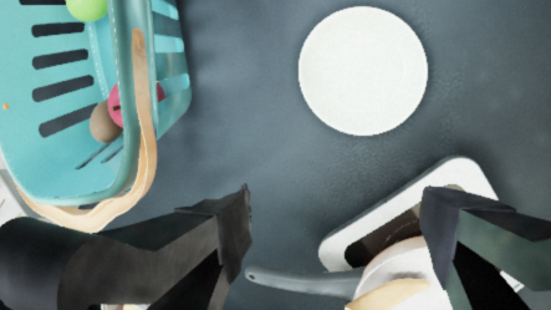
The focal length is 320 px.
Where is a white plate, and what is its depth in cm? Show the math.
Position in the image: (386, 71)
Edges: (317, 25), (408, 116)
Span in the image = sqrt((408 - 317)**2 + (116 - 25)**2) = 129 px
Real span ~ 9.8 cm
Depth = focal length * real span / span in the image = 320 * 9.8 / 129 = 24.3 cm
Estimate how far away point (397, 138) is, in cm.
25.7
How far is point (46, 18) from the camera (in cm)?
22.6
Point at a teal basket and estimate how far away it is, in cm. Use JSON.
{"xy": [126, 60], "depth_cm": 14.4}
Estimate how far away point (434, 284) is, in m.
0.245
